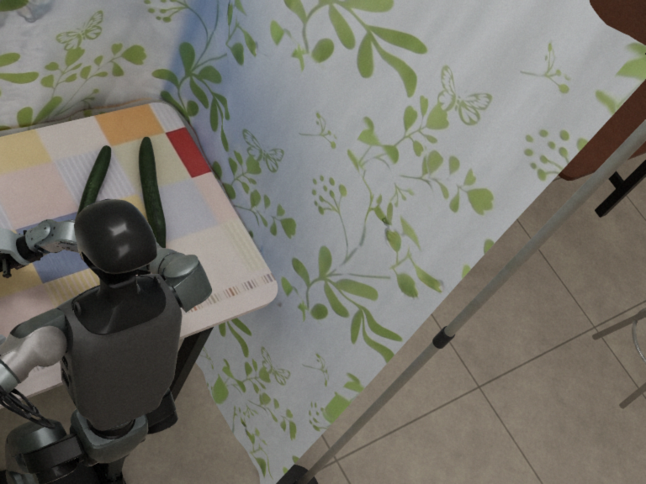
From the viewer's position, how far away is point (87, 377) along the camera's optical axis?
5.142 feet

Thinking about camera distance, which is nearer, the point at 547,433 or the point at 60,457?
the point at 60,457

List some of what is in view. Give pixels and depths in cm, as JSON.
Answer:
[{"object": "green cucumber", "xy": [148, 153], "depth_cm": 213.6}]

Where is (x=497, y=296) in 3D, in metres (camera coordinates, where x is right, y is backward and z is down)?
(0.627, -3.304, 0.195)

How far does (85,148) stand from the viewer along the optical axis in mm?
2130

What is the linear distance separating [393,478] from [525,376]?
2.166 feet

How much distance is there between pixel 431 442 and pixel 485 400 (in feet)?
0.899

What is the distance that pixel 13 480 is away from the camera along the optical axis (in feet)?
6.721

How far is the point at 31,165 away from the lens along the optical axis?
205.6cm

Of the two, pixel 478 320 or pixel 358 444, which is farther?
pixel 478 320

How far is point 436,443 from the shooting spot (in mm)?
2894

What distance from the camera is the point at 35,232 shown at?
1780 mm

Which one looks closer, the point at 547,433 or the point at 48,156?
the point at 48,156

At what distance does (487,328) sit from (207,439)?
1.101m

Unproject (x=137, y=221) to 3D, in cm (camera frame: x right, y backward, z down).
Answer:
(-29.1, -144.4, -3.2)

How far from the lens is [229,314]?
2.021 meters

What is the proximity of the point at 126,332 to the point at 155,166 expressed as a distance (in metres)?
0.671

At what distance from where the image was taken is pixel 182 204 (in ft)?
7.011
